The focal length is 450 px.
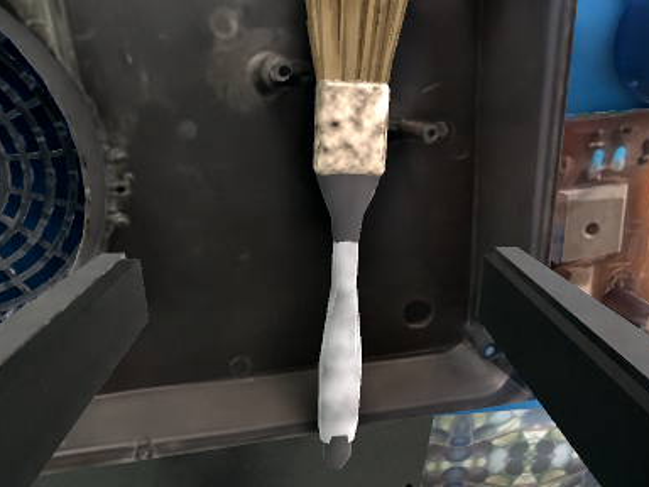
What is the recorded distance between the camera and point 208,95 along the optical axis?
0.150m

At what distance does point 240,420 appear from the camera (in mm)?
176

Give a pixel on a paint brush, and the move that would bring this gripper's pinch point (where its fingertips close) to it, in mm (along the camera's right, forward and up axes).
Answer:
[362, 87], offset (15, 62, 58)

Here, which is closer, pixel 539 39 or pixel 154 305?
pixel 539 39

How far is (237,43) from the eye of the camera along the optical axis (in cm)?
14.6

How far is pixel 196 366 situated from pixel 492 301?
140mm

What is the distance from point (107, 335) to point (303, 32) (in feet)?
0.391

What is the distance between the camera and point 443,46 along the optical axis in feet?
0.508

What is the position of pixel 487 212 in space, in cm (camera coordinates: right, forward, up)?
(6.3, 17.3, 1.2)

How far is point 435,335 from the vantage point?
19.3cm

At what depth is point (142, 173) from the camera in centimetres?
15.5

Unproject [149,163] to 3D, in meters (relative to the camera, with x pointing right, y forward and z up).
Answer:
(-0.060, 0.154, 0.028)

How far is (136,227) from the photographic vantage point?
0.161m

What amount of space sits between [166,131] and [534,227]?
0.133 metres

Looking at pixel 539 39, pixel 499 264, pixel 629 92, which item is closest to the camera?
pixel 499 264

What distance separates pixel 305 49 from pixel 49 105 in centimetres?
8.9

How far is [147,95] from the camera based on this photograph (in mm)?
148

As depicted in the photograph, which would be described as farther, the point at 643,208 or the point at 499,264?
the point at 643,208
